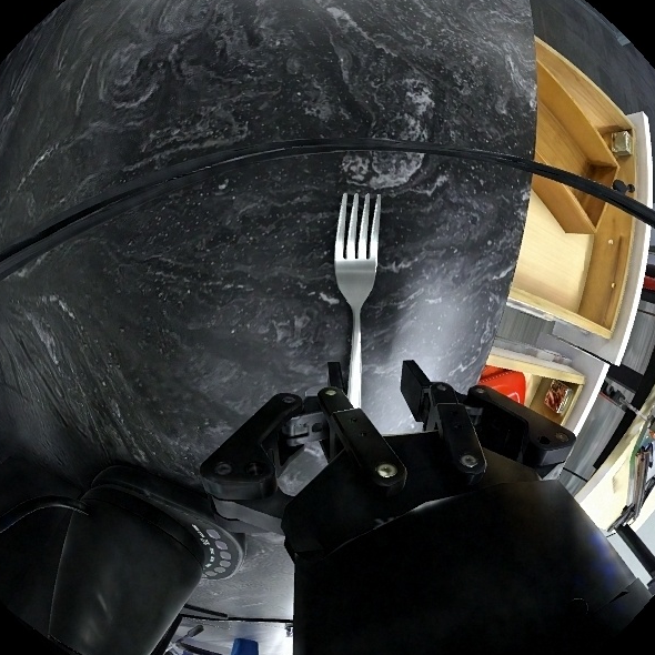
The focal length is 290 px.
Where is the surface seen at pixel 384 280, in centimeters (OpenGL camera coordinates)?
(3.6, 3.0, -17.9)

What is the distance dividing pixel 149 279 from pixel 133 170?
0.260 feet

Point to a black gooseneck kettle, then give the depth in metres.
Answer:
[127,585], 0.117 metres

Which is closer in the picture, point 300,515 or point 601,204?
point 300,515

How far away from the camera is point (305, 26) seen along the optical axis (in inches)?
4.92

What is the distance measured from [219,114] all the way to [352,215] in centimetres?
11.3

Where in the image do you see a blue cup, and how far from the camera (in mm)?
[241,645], 362 mm

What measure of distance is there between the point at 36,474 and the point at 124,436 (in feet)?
0.725

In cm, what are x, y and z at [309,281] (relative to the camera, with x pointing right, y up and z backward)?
(-1.1, 2.8, -17.7)

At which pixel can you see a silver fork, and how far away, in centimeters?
[353, 276], 17.6 centimeters

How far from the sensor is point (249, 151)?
88 millimetres

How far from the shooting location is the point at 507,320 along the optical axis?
3.659ft

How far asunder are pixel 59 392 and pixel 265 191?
0.866 ft

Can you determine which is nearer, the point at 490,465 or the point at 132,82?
the point at 490,465

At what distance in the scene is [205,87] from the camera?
13.6 cm

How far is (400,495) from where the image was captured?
0.226ft

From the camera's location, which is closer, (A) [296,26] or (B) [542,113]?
(A) [296,26]

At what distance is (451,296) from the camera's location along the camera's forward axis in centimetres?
18.4

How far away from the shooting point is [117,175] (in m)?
0.147

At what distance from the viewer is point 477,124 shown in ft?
0.495
